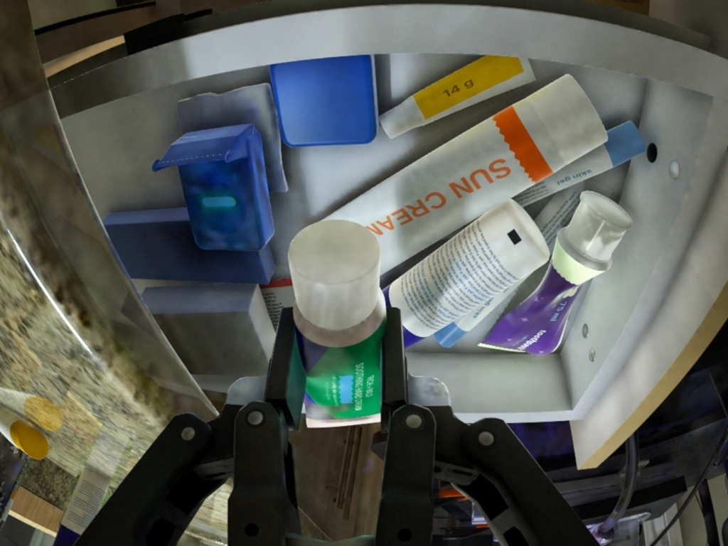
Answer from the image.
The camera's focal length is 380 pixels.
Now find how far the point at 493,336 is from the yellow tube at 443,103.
Approx. 159 millimeters.
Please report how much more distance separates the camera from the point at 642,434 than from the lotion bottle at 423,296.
Approx. 145 millimeters.
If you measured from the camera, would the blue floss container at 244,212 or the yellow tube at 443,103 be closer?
The yellow tube.
